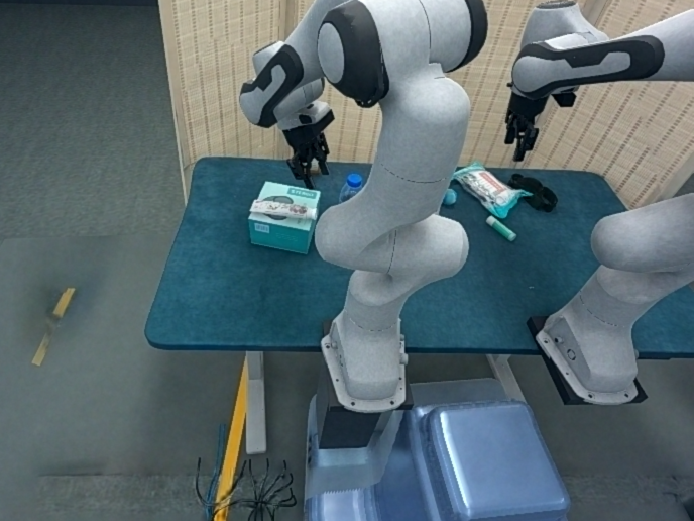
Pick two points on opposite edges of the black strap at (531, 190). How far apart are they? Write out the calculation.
Actual size ≈ 16.8 cm
Edges: (511, 175), (553, 207)
Size in the image = √((553 - 511)² + (207 - 175)²) = 53 px
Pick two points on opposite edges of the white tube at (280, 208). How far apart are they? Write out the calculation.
Actual size ≈ 17.6 cm
Edges: (252, 205), (316, 213)
Size in the image = √((316 - 252)² + (213 - 205)²) = 64 px
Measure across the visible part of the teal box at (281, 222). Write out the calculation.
Actual size ≈ 18.5 cm
Edges: (277, 248), (289, 185)
Size in the image = √((289 - 277)² + (248 - 185)²) = 64 px
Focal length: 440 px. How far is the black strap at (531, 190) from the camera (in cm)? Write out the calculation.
Depth = focal length · actual size / size in the image = 440 · 16.8 / 53 = 139.5 cm
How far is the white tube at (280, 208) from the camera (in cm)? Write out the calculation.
Depth = focal length · actual size / size in the image = 440 · 17.6 / 64 = 121.0 cm
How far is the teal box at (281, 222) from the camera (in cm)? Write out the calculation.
Depth = focal length · actual size / size in the image = 440 · 18.5 / 64 = 127.2 cm
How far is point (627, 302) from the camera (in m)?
0.831
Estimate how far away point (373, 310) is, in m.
0.798
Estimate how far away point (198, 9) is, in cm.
124.3
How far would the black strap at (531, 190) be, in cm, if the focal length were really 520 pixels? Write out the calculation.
Depth = focal length · actual size / size in the image = 520 · 16.8 / 53 = 164.8 cm
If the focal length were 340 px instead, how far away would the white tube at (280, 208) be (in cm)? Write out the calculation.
Depth = focal length · actual size / size in the image = 340 · 17.6 / 64 = 93.5 cm
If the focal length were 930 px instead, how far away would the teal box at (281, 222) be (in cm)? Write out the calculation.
Depth = focal length · actual size / size in the image = 930 · 18.5 / 64 = 268.8 cm
